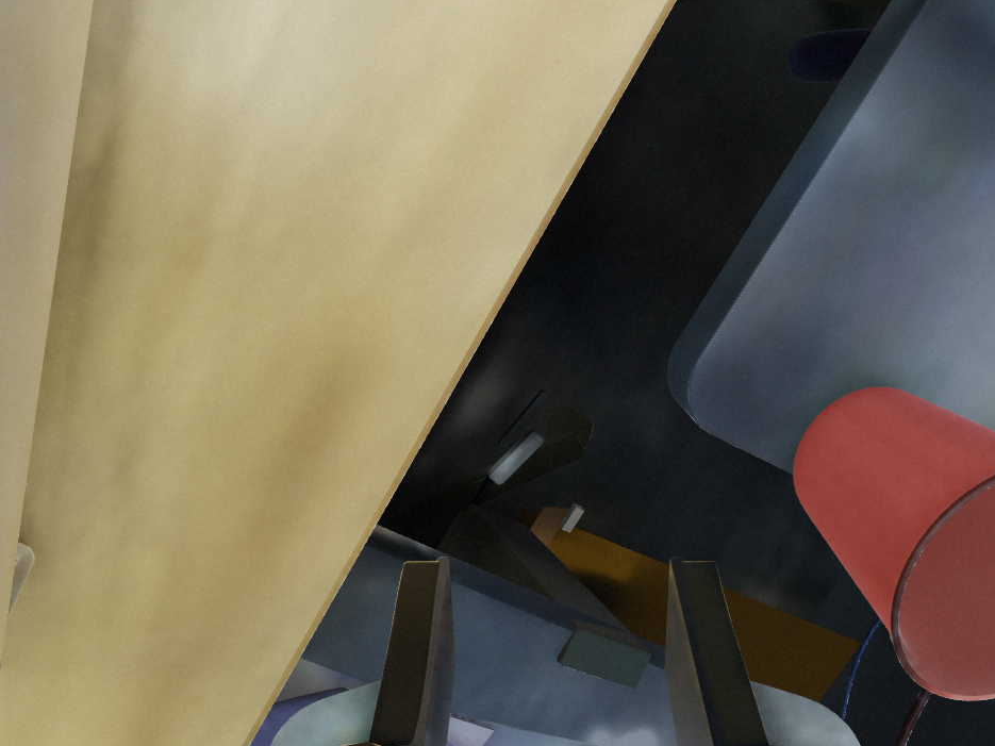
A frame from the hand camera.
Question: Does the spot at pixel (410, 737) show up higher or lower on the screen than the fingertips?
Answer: lower

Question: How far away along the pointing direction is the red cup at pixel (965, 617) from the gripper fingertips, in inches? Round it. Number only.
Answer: 5

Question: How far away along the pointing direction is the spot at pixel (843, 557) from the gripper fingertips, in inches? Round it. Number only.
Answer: 5

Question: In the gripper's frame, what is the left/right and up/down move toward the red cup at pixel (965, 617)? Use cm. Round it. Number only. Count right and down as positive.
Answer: [14, 10]

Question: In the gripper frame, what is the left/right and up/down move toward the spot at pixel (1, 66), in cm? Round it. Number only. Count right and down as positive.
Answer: [-8, -8]

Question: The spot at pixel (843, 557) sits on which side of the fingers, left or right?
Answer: right

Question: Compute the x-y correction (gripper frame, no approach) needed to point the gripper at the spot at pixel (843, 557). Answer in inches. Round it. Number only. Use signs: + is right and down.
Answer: [4, 3]

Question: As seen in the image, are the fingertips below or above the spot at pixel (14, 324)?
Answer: below

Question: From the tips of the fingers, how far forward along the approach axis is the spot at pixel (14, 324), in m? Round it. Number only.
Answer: 0.04

